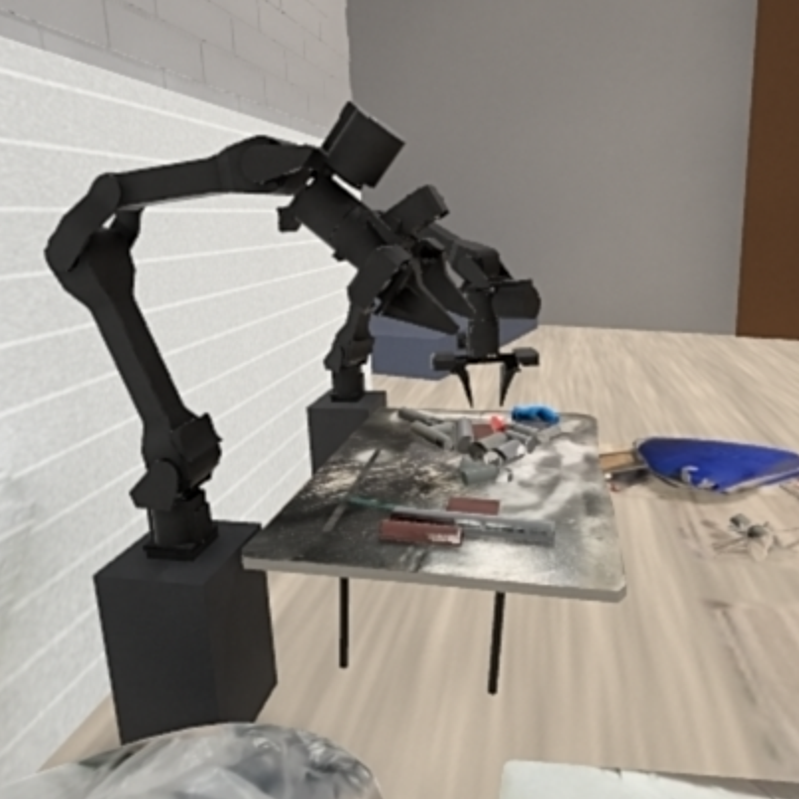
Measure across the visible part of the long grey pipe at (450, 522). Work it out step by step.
True span ≈ 20.2 cm
Opposite edges: (390, 517), (554, 531)
Apparent span = sqrt((554 - 390)^2 + (531 - 517)^2) = 165 px
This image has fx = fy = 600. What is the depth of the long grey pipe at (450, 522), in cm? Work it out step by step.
Depth = focal length * true span / apparent span = 600 * 20.2 / 165 = 73.5 cm
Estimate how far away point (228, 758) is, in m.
0.616
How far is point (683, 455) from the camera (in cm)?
138.2
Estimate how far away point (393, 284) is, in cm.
53.6
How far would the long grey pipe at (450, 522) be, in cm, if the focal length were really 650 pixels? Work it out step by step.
Depth = focal length * true span / apparent span = 650 * 20.2 / 165 = 79.6 cm
